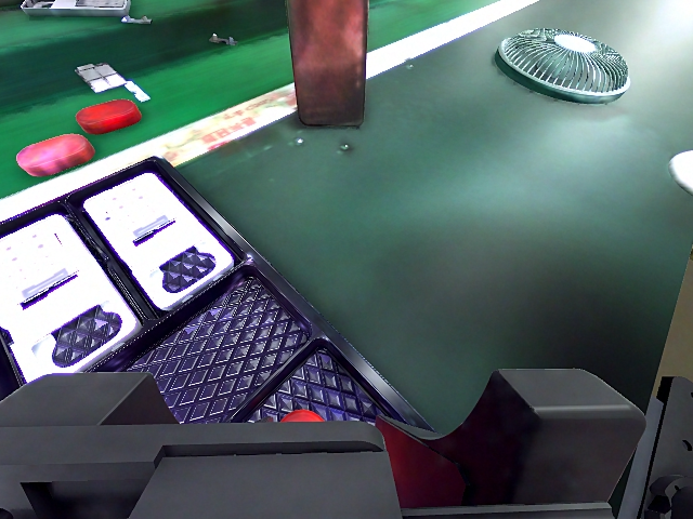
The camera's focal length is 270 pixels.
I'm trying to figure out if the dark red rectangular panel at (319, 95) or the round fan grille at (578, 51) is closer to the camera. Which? the dark red rectangular panel
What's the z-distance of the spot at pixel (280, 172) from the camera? 28.3 cm
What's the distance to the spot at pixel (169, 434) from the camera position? 3.5 cm
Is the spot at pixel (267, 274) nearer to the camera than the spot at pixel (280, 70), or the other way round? the spot at pixel (267, 274)
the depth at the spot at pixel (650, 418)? 19.1 cm
